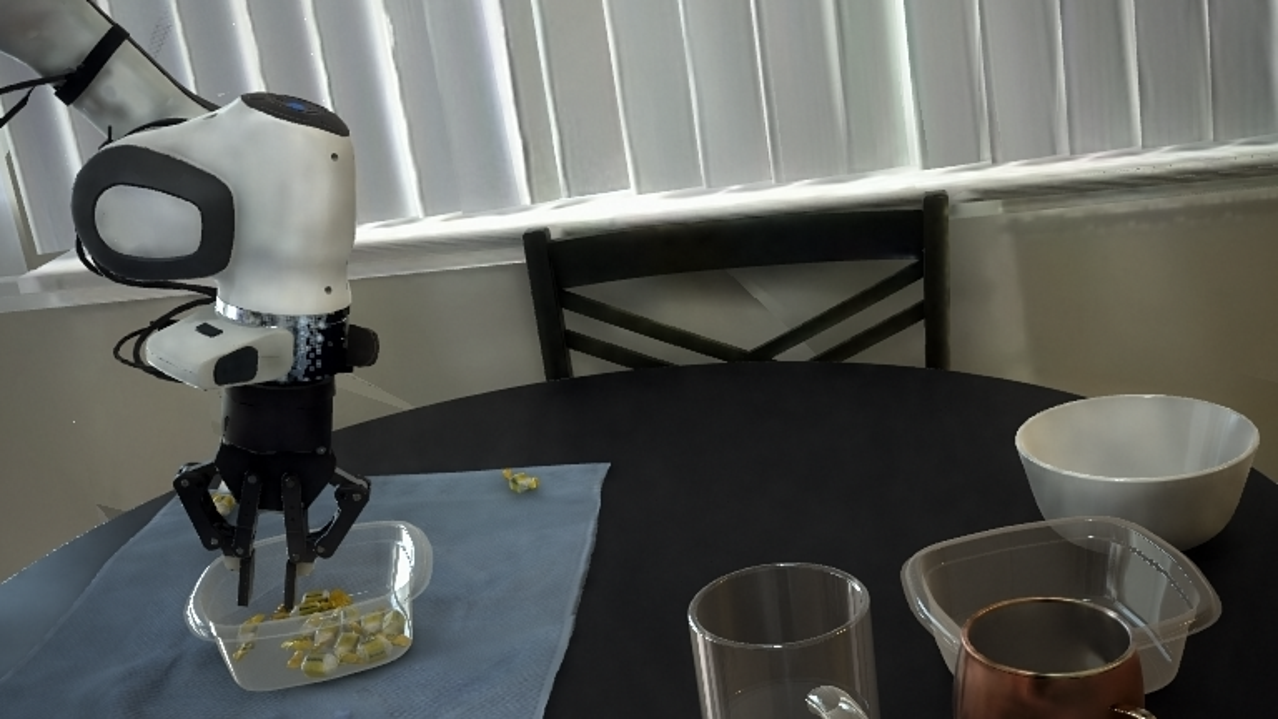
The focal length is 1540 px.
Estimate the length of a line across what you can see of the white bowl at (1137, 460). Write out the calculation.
Physical size ≈ 15.7 cm
Edges: (1016, 436), (1244, 487)
Apparent size = √((1244 - 1016)² + (487 - 436)²) = 234 px
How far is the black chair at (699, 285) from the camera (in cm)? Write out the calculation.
Physical size ≈ 44.3 cm
Edges: (531, 290), (949, 280)
Apparent size = √((949 - 531)² + (290 - 280)²) = 418 px
Depth = focal length × physical size / apparent size = 1540 × 44.3 / 418 = 163.2 cm
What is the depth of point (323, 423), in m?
1.046
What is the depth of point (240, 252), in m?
0.985
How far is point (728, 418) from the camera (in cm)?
143.2
